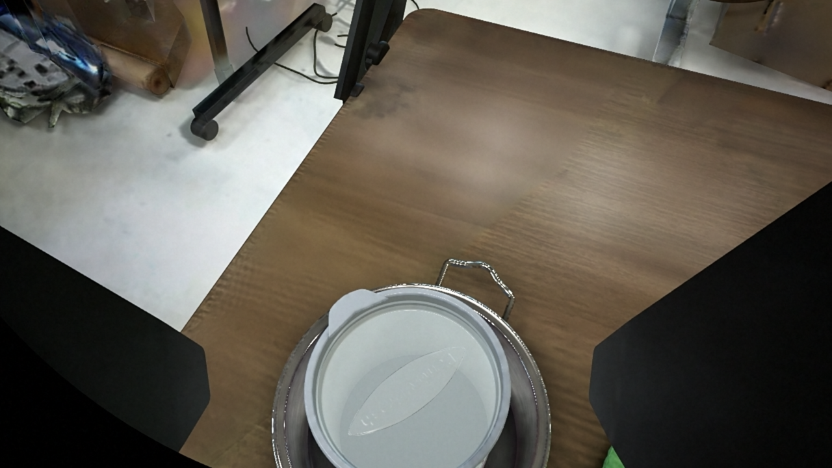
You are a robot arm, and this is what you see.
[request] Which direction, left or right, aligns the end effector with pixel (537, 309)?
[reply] right
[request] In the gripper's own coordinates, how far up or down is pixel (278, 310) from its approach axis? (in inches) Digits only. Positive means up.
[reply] -2
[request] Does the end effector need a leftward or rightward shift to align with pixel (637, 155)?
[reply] right
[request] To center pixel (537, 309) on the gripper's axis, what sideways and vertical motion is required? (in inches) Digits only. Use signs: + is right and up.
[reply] 2, -2
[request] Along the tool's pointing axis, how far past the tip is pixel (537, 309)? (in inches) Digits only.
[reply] 5
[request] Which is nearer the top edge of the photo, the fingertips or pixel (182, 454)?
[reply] the fingertips
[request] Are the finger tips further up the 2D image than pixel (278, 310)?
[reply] no
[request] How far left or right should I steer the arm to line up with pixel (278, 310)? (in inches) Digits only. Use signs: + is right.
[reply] -2
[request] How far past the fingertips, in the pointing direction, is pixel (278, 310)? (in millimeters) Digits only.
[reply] 136
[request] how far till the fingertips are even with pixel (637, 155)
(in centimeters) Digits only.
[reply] 21
